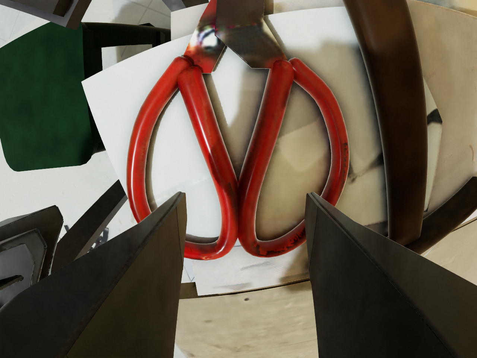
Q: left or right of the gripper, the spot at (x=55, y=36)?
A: left
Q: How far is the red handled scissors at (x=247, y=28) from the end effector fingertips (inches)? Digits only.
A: 3.2
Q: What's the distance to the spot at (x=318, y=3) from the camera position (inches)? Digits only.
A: 3.7
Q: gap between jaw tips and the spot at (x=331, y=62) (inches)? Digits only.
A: 3.3
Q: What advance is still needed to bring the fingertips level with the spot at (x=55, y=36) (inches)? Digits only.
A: 8.4
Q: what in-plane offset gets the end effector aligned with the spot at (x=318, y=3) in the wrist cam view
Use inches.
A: 1.4 right, 4.0 up
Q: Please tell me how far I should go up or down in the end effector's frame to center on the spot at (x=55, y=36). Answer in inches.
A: 7.4 up
